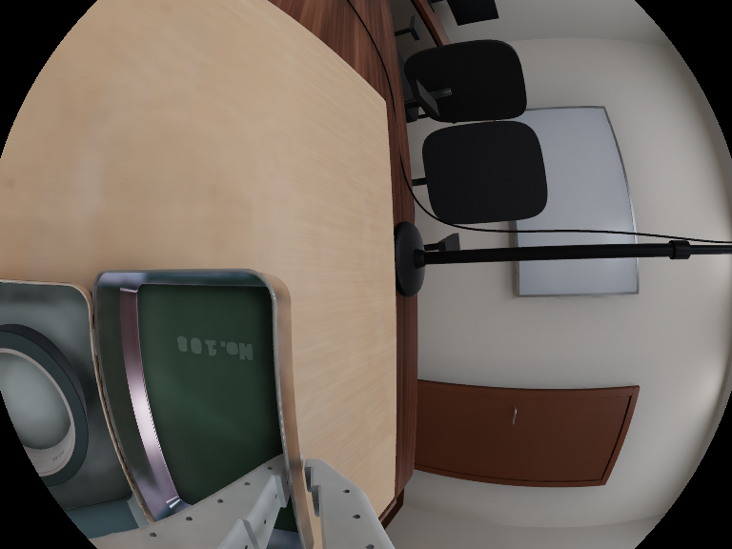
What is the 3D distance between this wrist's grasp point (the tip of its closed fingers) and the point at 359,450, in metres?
0.21

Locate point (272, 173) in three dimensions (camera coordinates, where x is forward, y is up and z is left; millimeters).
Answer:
(162, 68, 63)

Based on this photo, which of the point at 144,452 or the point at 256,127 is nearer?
the point at 144,452

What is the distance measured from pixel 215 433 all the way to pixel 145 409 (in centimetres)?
3.6

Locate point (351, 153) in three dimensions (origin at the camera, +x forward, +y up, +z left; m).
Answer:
(0.245, 0.120, 0.015)

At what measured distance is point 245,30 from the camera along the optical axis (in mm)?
123

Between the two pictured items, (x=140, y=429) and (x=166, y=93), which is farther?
(x=166, y=93)

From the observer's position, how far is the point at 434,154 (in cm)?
108.3

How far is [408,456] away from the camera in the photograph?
1.373 ft

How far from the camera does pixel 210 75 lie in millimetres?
111

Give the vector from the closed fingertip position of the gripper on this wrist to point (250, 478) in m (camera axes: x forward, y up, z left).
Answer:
(-0.024, 0.009, 0.025)

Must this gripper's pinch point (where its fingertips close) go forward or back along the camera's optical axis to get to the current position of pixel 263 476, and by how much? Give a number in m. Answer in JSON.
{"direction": "back", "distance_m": 0.021}

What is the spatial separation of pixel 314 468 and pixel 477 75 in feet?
4.47

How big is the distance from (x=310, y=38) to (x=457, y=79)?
1126mm

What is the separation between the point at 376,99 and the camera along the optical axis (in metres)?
0.30

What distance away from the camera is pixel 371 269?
273mm

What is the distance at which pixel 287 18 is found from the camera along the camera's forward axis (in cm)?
15.5

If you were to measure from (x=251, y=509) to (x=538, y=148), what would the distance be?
1.31 m

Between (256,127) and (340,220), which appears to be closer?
(256,127)

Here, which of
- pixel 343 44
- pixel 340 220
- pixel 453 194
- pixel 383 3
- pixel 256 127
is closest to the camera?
pixel 256 127

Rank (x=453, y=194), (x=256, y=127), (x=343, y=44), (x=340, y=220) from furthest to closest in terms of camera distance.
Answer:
1. (x=453, y=194)
2. (x=343, y=44)
3. (x=340, y=220)
4. (x=256, y=127)

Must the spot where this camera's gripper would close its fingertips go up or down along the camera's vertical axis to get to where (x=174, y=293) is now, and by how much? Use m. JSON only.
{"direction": "up", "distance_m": 0.056}

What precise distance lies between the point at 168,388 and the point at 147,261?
0.06 m

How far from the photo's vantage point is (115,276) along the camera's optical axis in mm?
65

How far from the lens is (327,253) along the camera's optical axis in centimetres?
21.3

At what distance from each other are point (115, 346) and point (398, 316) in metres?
0.34

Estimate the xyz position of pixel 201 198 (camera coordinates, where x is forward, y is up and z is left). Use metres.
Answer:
(0.120, 0.041, 0.089)
